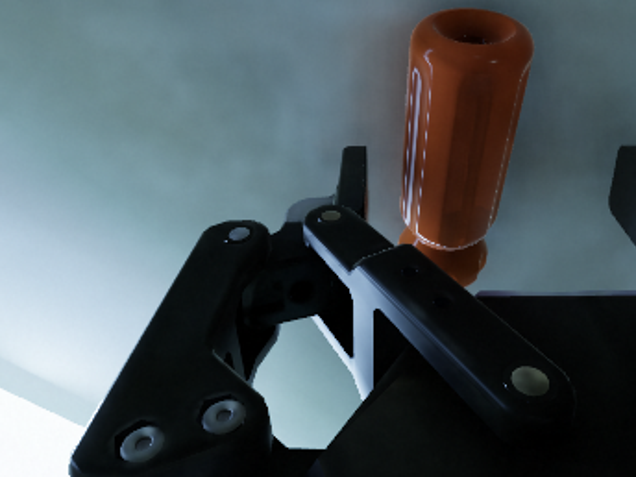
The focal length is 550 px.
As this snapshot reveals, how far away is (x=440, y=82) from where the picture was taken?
0.396ft

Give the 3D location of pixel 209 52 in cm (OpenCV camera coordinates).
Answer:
(-3.0, -5.3, 15.3)

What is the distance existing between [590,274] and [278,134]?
5.16 inches

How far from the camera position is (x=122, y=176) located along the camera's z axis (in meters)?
0.189

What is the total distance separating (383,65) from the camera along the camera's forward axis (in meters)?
0.150

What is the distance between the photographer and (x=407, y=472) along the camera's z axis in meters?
0.070

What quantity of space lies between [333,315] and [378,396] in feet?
0.147

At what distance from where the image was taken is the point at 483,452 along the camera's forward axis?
0.231ft

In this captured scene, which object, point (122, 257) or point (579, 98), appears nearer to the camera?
point (579, 98)

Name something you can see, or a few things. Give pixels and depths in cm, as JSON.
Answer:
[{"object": "orange screwdriver", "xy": [442, 100], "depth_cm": 12.4}]

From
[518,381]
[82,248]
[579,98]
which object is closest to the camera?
[518,381]

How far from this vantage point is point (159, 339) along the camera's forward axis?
0.090 meters

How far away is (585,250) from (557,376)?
143 millimetres

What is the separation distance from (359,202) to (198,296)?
0.044 m

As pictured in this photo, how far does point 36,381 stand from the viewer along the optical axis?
288 millimetres

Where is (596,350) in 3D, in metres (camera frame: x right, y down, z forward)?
(0.043, 0.017, 0.083)

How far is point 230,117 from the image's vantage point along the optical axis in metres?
0.168

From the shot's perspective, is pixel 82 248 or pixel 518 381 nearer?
pixel 518 381
